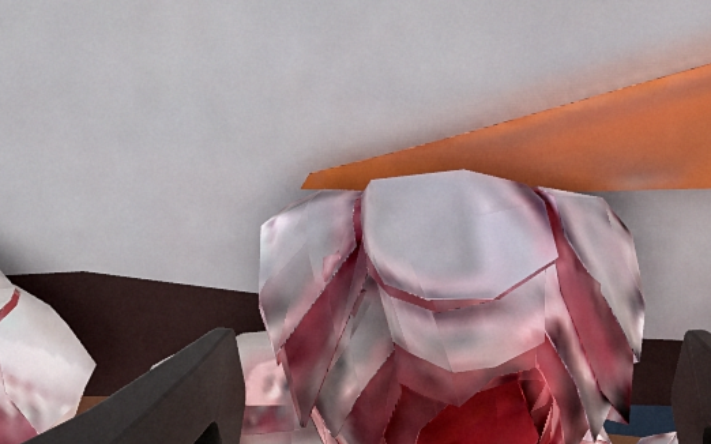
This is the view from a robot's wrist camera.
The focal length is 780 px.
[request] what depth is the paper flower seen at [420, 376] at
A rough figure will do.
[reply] 10 centimeters.
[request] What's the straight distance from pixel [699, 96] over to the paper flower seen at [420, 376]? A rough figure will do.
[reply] 6 centimeters.
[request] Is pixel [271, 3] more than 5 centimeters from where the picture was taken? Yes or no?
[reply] Yes.
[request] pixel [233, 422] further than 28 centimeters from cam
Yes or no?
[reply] No.
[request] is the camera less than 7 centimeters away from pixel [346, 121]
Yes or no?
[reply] No.
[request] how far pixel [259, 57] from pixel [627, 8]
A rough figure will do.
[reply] 5 centimeters.
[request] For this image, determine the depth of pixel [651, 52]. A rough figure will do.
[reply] 11 centimeters.
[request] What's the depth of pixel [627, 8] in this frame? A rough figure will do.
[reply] 11 centimeters.
